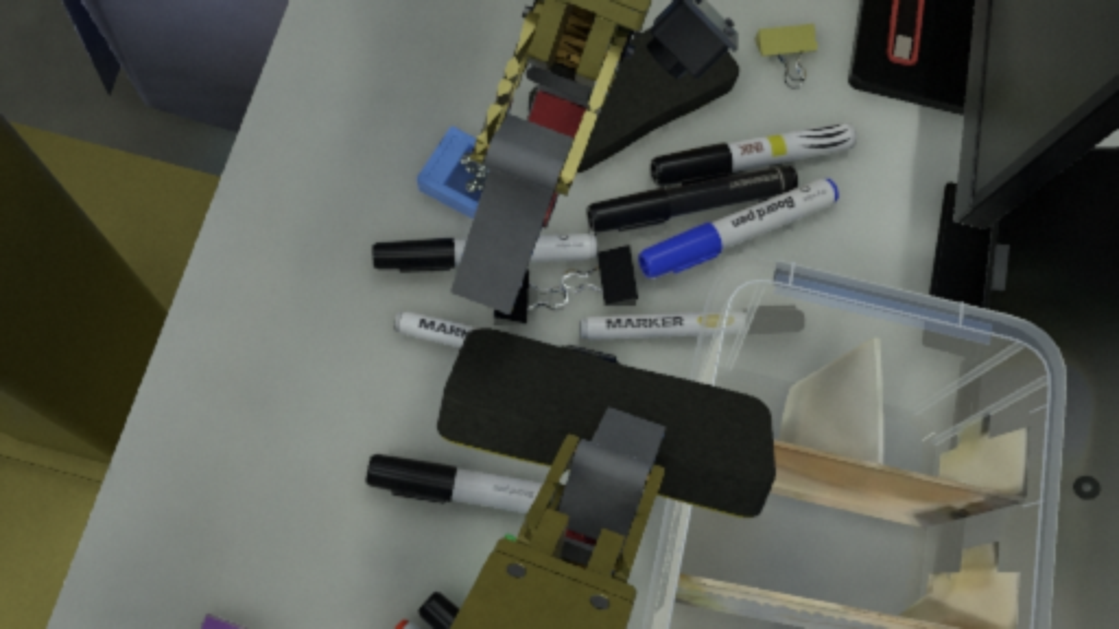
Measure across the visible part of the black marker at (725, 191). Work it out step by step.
Actual span ≈ 8.3 cm
Edges: (670, 203), (797, 177)
Apparent span = √((797 - 670)² + (203 - 177)²) = 130 px
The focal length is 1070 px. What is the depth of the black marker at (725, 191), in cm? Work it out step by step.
Depth = focal length · actual span / apparent span = 1070 · 8.3 / 130 = 68.3 cm
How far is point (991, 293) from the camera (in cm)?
62.9
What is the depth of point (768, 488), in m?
0.402
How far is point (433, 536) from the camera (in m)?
0.595
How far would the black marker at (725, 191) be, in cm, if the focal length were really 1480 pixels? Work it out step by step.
Depth = focal length · actual span / apparent span = 1480 · 8.3 / 130 = 94.5 cm
